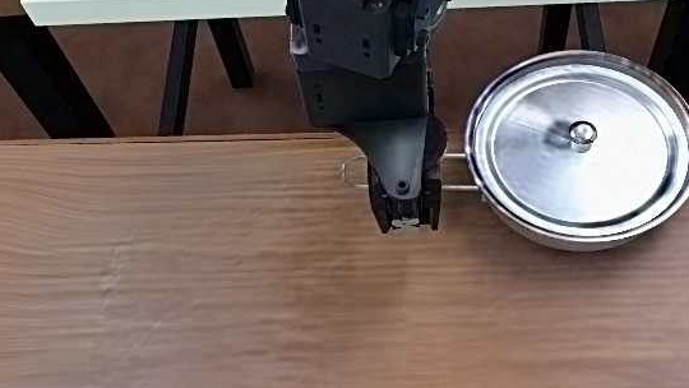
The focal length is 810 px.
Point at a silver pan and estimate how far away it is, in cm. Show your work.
Location: (536, 231)
Edge pixels: (481, 92), (681, 206)
Size in the image = √((681 − 481)² + (206 − 92)²) = 230 px
Physical size ≈ 10.7 cm
Distance = focal length × physical size / size in the image = 810 × 10.7 / 230 = 37.7 cm
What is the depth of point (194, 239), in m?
0.398
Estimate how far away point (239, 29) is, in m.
1.233
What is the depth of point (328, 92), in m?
0.293
